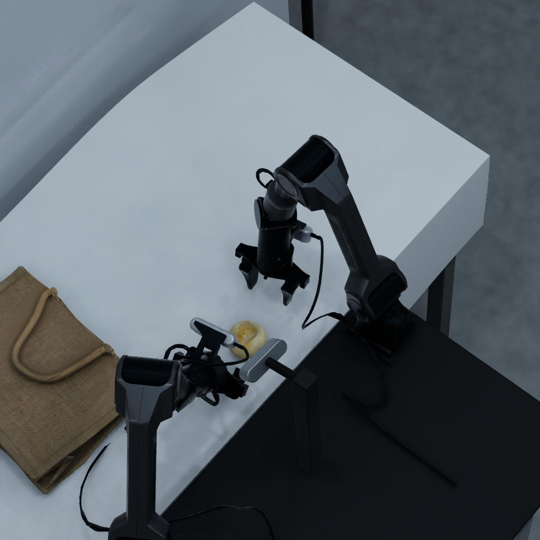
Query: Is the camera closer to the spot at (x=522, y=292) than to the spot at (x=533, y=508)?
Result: no
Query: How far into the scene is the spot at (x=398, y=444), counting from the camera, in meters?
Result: 3.09 m from the camera.
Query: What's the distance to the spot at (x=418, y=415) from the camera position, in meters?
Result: Somewhere near 3.11 m.
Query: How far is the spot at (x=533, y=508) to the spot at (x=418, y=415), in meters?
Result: Around 0.25 m, point to point.
